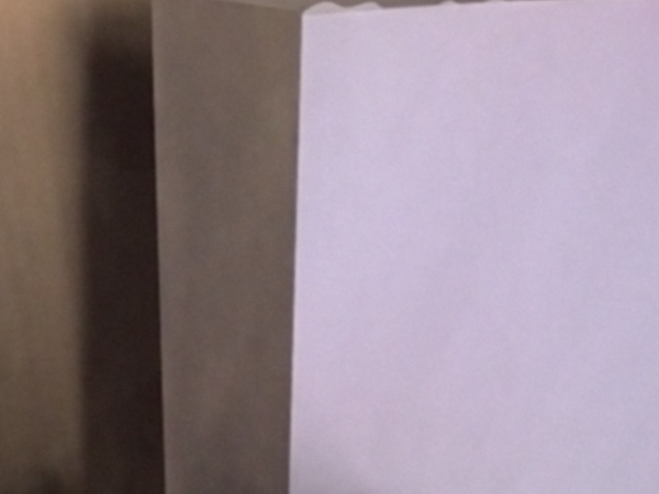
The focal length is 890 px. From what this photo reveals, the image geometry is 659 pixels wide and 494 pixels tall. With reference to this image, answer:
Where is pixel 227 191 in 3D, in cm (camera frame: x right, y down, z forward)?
(-0.9, -0.5, 7.6)

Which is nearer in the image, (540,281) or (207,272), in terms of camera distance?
(207,272)

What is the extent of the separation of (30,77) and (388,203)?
0.109 feet

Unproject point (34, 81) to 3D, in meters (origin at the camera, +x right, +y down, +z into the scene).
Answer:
(-0.026, -0.014, 0.076)

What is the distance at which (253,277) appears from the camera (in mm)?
76

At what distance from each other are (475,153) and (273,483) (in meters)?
0.036

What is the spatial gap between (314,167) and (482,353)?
0.037m

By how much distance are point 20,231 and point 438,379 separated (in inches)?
1.75

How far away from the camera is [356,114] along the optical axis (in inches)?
2.84

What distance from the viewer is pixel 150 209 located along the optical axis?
10.6 cm

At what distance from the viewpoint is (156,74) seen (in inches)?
3.14

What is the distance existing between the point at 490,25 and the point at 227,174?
2.8 centimetres

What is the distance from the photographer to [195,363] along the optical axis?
0.086m

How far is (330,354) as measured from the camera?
0.259 feet

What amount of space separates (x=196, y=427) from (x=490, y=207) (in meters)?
0.037

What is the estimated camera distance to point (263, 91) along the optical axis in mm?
69

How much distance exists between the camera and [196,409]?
88mm

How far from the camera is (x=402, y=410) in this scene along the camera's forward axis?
0.295ft

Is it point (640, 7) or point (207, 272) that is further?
point (640, 7)

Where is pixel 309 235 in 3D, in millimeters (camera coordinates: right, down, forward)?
(-2, -1, 72)

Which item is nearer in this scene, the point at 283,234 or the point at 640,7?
the point at 283,234
